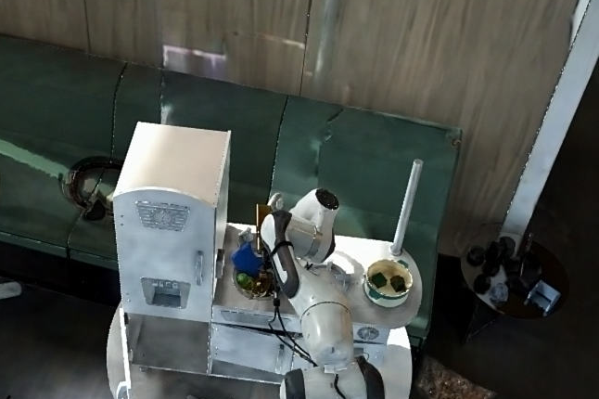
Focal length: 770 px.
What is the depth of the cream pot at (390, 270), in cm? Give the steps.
True size ~ 13.5 cm
Edges: (386, 306), (390, 259)
Size in pixels = sqrt((390 - 386)**2 + (306 - 259)**2) = 47 px
Depth = focal length * true size / size in pixels = 770 * 13.5 / 47 = 221.2 cm
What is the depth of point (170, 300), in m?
2.157
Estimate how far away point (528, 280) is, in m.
3.228
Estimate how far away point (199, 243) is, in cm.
195.4
